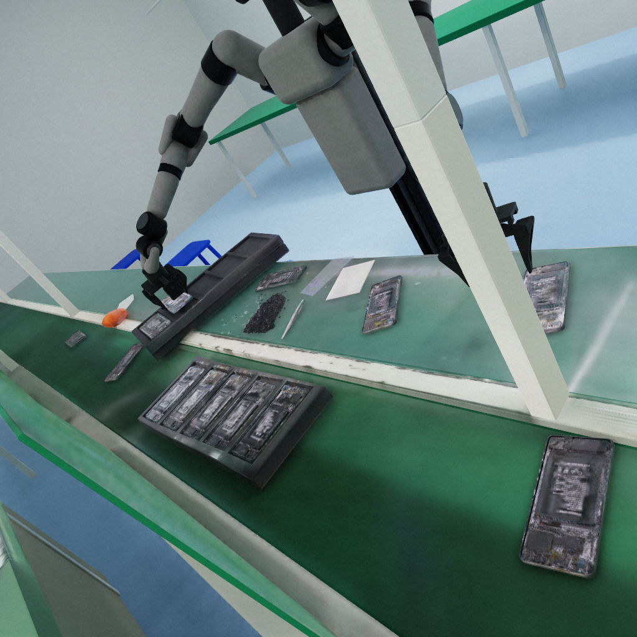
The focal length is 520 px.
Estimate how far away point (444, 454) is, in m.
0.719
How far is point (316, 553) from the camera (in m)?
0.707
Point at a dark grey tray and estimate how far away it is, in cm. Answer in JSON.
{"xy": [239, 256], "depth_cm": 162.3}
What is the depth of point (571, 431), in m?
0.640
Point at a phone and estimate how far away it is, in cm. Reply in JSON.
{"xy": [194, 430], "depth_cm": 105.7}
